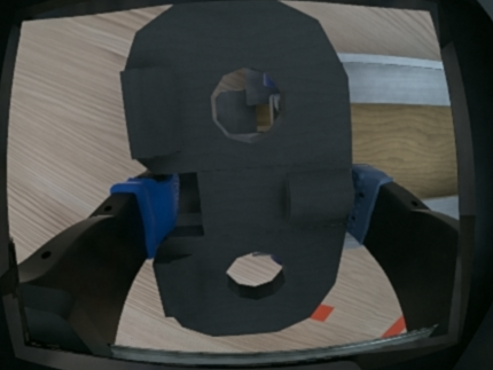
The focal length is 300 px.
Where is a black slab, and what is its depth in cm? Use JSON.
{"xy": [224, 186], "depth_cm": 10.8}
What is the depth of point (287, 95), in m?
0.10
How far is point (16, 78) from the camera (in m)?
0.20
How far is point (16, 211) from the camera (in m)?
0.25
